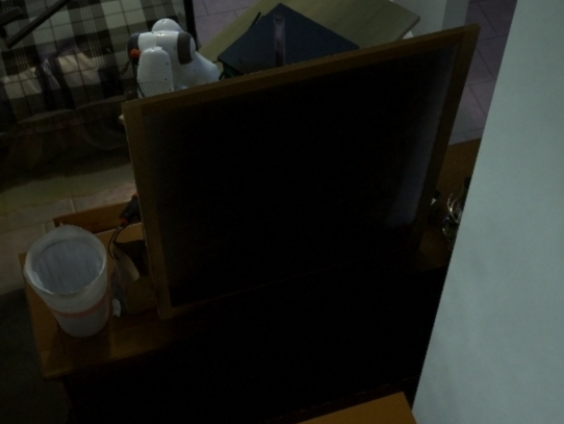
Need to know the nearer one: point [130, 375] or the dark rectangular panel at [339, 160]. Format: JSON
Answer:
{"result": "dark rectangular panel at [339, 160]"}
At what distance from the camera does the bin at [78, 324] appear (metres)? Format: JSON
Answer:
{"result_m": 3.02}
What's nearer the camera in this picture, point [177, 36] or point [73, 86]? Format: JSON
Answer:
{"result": "point [177, 36]"}
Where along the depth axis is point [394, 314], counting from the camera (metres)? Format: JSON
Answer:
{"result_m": 3.46}
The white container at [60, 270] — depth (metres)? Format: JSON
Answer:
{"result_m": 3.05}
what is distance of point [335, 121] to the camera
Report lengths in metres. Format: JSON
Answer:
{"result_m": 2.55}
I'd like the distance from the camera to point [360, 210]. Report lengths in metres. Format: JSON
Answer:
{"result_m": 2.98}
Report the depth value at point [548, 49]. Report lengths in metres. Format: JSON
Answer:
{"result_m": 2.11}
